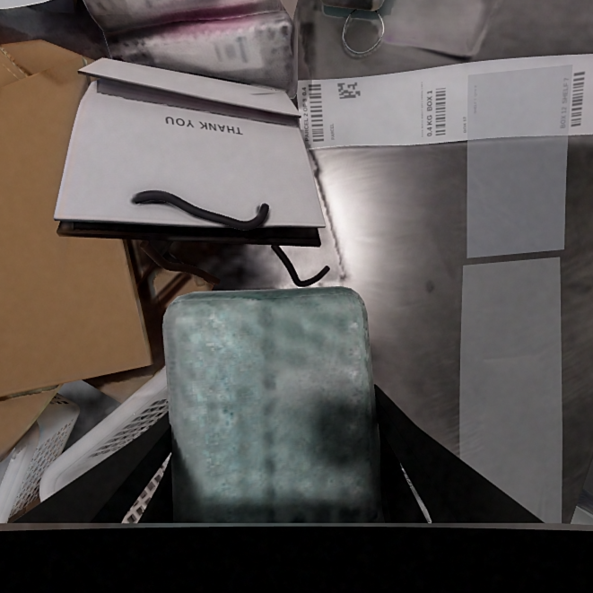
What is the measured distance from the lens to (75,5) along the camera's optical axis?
32.4 cm

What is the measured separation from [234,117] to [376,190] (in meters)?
0.166

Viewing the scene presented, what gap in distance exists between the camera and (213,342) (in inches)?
3.90

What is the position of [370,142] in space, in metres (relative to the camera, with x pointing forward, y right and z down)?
(0.343, 0.083, -0.170)

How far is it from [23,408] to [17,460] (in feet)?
0.193

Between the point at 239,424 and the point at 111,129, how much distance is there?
229mm

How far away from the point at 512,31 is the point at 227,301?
0.435 meters

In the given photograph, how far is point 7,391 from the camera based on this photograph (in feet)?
0.805

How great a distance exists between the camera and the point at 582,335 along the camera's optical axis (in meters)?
0.314

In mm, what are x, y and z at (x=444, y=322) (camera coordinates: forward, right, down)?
(332, 165, 30)

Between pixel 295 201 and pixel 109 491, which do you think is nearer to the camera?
pixel 109 491

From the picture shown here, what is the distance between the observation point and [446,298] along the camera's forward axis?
1.090 ft

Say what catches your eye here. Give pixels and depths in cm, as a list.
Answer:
- white label strip (428, 91): 33.7 cm
- white paper gift bag (227, 184): 22.0 cm

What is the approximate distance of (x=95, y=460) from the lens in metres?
0.299

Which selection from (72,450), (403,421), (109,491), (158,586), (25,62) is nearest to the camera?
(158,586)

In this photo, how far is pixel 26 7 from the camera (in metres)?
0.333

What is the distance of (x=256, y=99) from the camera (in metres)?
0.280

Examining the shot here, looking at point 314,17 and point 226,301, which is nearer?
point 226,301
